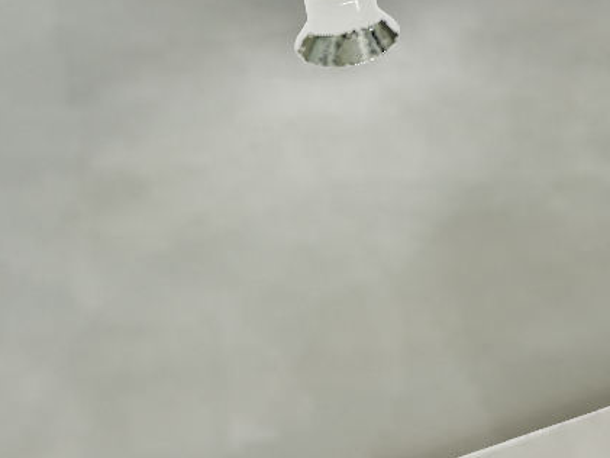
Q: What distance is there between pixel [84, 74] and pixel [442, 173]? I need it in cm. Reply in plain English.
A: In the real scene, pixel [84, 74] and pixel [442, 173] are separated by 6.3 cm, point to point.
Q: Can you tell if pixel [19, 357] is closer to the camera than pixel [573, 445]? Answer yes or no.
A: No.
Q: How far away does pixel [504, 248] sit from the point where this was shot? I need it in cm. Reply in plain English.
A: Measured from the camera, pixel [504, 248] is 21.5 cm away.
